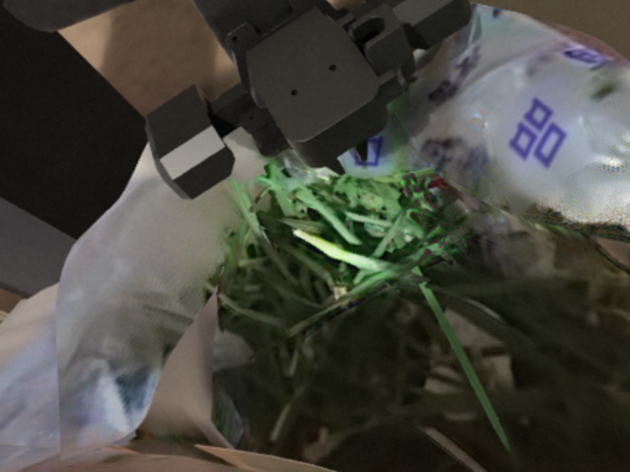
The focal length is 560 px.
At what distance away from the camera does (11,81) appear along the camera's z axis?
36.0 cm

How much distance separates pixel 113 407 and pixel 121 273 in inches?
3.81

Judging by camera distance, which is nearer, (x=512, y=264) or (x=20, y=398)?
(x=20, y=398)

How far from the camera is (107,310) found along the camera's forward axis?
0.285m

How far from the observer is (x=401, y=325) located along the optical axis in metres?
0.409

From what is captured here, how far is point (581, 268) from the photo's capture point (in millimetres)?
411

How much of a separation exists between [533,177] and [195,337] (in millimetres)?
326

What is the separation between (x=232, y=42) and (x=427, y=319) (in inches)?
9.37

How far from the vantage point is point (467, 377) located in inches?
15.28

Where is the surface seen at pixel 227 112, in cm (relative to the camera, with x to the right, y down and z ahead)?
(-4.9, -6.8, 31.1)

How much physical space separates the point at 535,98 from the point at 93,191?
31.3 cm

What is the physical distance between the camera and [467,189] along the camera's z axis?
371 millimetres

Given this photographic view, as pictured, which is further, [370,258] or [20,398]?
[370,258]

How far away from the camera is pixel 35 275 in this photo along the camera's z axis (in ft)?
1.540

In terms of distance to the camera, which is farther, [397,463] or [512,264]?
[512,264]

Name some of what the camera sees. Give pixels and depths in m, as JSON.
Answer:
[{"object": "green leaf", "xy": [457, 345], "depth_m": 0.384}]

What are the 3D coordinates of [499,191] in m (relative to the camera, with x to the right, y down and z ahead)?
(0.110, -0.026, 0.335)

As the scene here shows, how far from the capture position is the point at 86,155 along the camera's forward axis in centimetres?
42.1
